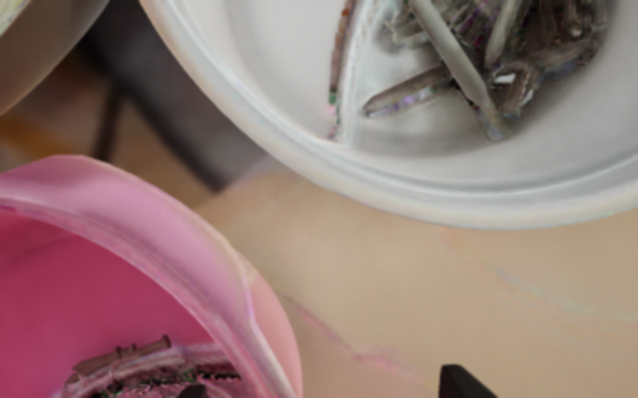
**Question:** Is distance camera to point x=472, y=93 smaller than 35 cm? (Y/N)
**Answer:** Y

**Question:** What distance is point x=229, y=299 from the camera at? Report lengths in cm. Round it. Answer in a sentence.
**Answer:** From where the picture was taken, point x=229, y=299 is about 10 cm away.

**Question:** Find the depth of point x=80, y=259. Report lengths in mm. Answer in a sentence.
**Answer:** From the lens, point x=80, y=259 is about 183 mm away.

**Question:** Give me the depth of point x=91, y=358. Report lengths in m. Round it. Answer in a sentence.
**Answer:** The camera sees point x=91, y=358 at a depth of 0.18 m.

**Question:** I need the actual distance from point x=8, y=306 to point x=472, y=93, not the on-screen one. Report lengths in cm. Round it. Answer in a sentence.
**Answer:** The 3D distance between point x=8, y=306 and point x=472, y=93 comes to 13 cm.

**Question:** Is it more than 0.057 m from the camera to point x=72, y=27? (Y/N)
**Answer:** Y

